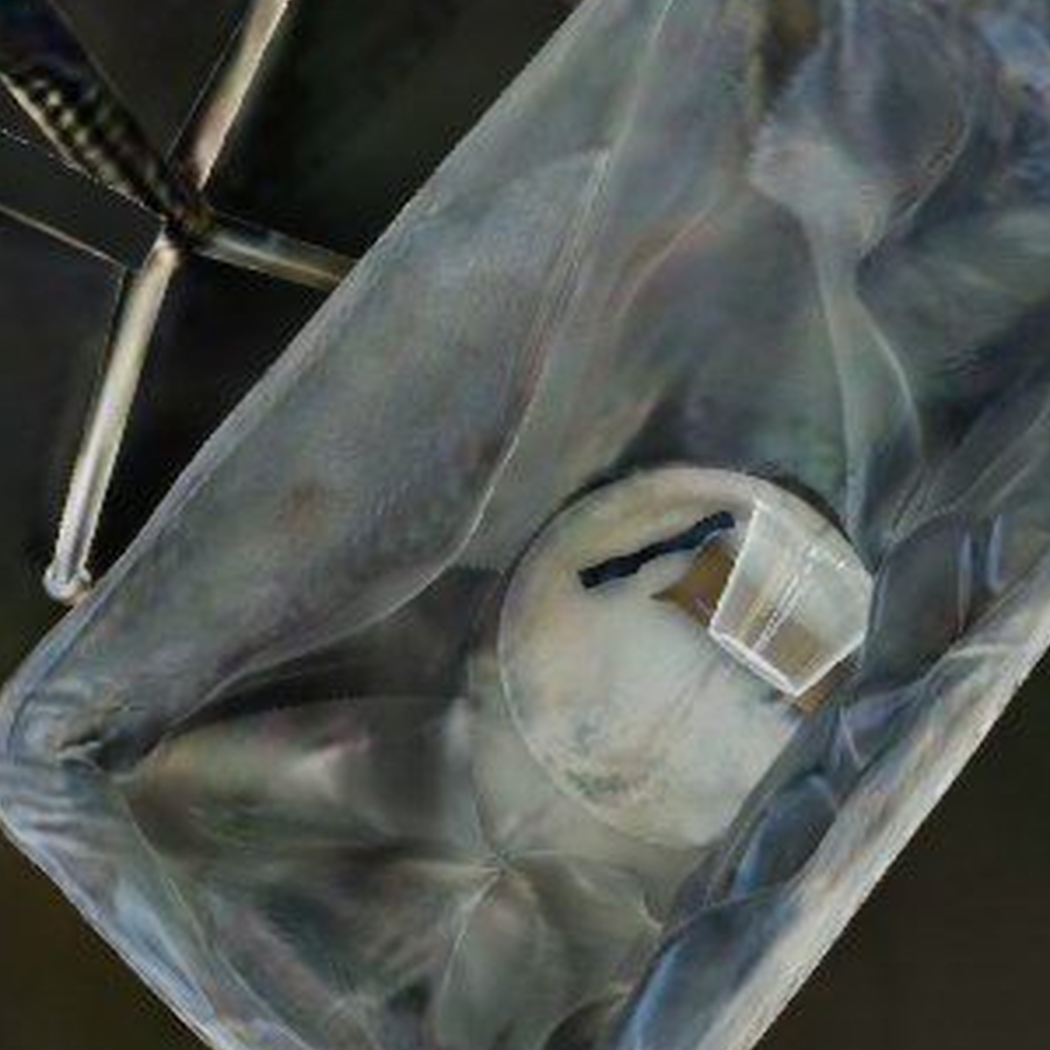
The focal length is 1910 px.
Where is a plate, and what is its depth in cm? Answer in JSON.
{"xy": [600, 726], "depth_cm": 103.7}
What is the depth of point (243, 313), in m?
1.547
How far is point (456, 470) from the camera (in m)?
0.750
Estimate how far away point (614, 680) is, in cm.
105.1
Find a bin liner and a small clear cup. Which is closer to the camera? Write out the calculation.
Bin liner: pixel (1020, 148), depth ~ 75.5 cm
Small clear cup: pixel (785, 638), depth ~ 97.3 cm
Comparison: 75.5 < 97.3
Closer: bin liner
